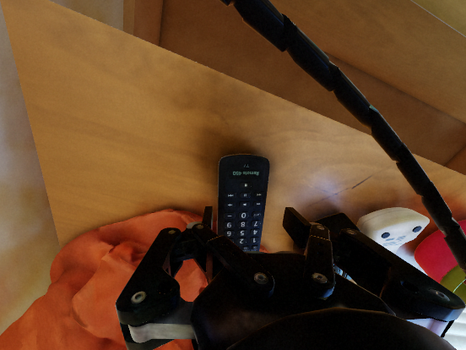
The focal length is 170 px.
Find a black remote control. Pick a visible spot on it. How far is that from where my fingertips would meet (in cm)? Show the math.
Where the fingertips would meet: at (247, 213), depth ~ 17.2 cm
Black remote control: at (246, 230), depth ~ 18.0 cm
Ahead = object depth - fingertip depth = 18.0 - 17.2 = 0.8 cm
Right of the fingertips ~ 0.2 cm
Down from the fingertips ~ 2.0 cm
Distance = sqrt(ahead**2 + right**2 + down**2) = sqrt(0.8**2 + 0.2**2 + 2.0**2) = 2.2 cm
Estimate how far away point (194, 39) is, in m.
0.282
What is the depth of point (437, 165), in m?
0.185
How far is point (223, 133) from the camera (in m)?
0.157
